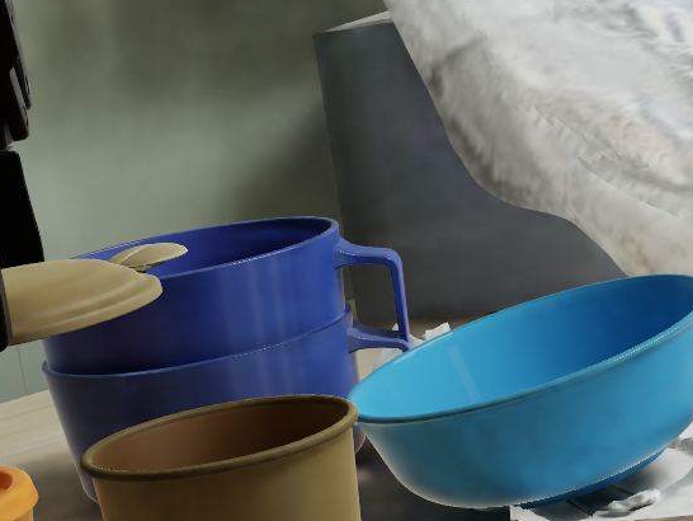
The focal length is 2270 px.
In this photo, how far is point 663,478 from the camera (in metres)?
0.670

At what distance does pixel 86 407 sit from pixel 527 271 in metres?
0.298

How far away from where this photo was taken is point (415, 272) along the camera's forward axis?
999mm

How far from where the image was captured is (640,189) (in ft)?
2.751

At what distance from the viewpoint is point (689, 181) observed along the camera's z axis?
83.5 cm

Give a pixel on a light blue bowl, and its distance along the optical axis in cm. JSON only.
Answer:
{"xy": [602, 408], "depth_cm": 62.7}

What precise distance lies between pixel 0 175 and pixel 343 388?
208 millimetres

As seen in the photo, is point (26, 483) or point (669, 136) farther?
point (669, 136)

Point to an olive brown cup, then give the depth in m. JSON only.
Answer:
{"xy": [225, 510], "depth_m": 0.536}

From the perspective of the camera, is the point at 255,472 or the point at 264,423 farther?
the point at 264,423

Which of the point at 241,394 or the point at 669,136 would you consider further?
the point at 669,136

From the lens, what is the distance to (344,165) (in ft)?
3.284

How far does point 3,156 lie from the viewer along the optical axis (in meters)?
0.572

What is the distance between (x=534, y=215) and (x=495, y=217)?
0.70 inches

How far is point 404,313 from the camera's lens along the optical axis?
0.759 meters

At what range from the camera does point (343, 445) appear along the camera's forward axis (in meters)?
0.555

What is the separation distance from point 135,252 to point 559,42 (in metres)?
0.378

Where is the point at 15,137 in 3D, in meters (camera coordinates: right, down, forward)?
(-0.084, -0.031, 0.575)

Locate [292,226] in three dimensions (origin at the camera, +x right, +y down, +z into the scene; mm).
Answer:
(-19, -12, 802)
